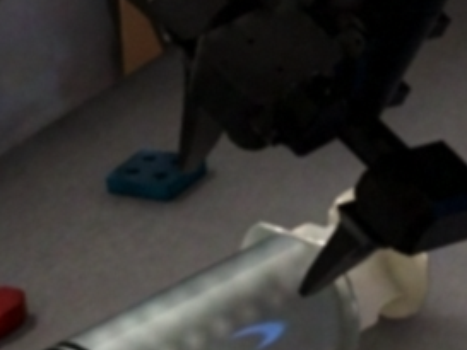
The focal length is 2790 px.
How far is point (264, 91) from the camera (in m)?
1.215
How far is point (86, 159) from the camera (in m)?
1.716
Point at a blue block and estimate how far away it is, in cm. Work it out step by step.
Pixel: (159, 171)
Endpoints: (112, 169), (196, 181)
Apparent span = sqrt((196 - 112)^2 + (181 - 169)^2) = 85 px
Physical span ≈ 5.1 cm
Distance from the camera = focal length * physical span / apparent span = 2790 * 5.1 / 85 = 167.4 cm
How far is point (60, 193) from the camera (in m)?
1.672
